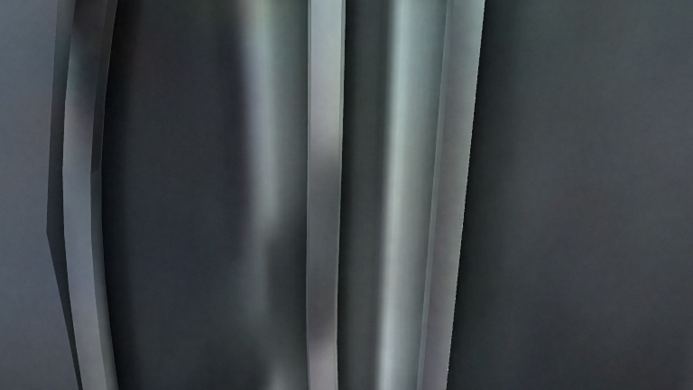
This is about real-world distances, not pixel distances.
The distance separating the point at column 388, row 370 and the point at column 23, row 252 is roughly 10.1 cm.
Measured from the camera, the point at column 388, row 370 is 6.4 cm away.
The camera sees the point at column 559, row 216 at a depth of 5.7 cm.
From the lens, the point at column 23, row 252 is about 14.1 cm away.
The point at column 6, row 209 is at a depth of 13.7 cm.
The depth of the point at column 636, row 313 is 6.0 cm.
